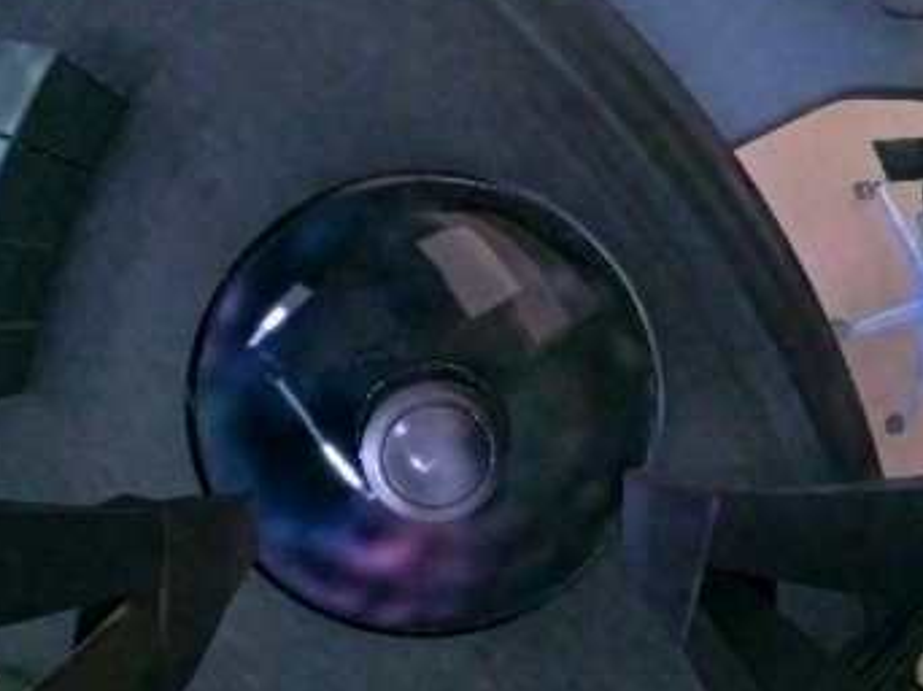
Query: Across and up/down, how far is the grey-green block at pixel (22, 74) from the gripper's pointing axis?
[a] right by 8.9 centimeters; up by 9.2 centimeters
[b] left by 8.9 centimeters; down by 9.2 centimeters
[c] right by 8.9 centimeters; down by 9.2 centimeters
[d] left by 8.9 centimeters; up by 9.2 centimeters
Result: [d] left by 8.9 centimeters; up by 9.2 centimeters
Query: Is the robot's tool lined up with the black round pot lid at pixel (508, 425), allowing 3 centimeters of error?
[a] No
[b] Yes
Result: [b] Yes
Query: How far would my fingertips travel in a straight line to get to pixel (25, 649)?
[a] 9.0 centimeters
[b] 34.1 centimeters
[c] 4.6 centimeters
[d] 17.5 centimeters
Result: [d] 17.5 centimeters
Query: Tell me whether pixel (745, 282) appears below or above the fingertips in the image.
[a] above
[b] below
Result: [a] above
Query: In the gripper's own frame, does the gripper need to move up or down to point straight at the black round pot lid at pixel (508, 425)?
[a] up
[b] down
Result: [a] up
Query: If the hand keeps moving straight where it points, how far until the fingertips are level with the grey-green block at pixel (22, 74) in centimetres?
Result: 0.6 centimeters
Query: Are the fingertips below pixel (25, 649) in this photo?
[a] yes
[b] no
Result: [b] no
